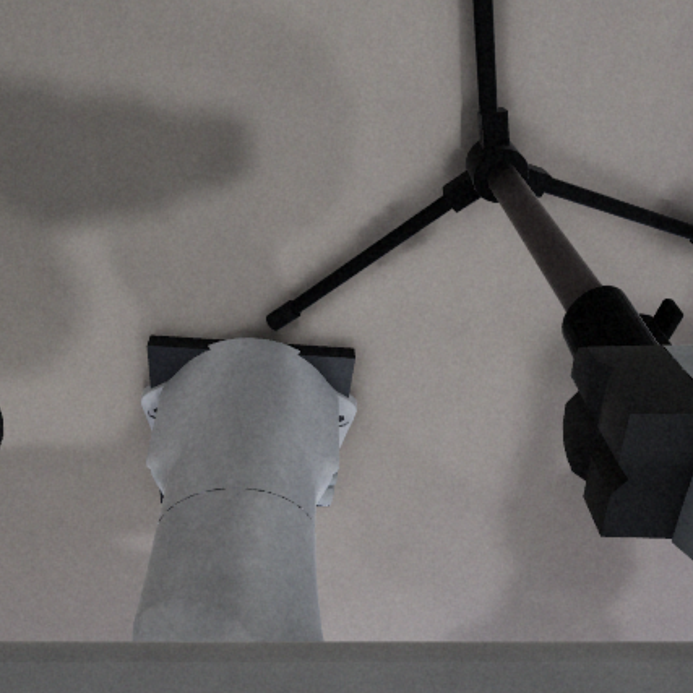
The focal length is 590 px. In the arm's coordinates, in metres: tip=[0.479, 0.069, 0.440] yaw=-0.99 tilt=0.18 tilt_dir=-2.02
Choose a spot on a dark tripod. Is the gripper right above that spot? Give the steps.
Dark tripod: at (588, 310)
Spot straight below the gripper: (303, 5)
Offset right in the picture: about 0.114 m
Offset up in the picture: about -0.085 m
Picture right, in the arm's axes = (cos(yaw), sin(yaw)) = (cos(-0.99), sin(-0.99)) = (0.549, -0.836)
Picture up, in the arm's axes = (-sin(yaw), cos(yaw)) = (0.836, 0.549)
Move = offset right * picture right + offset up * picture up = 0.114 * (0.549, -0.836) + (-0.085) * (0.836, 0.549) = (-0.008, -0.142) m
Goal = tip + move = (0.479, 0.069) + (-0.008, -0.142) = (0.471, -0.073) m
Distance to move = sqrt((-0.008)^2 + (-0.142)^2) = 0.142 m
Lined up (within 0.02 m)? 0.142 >= 0.02, so no
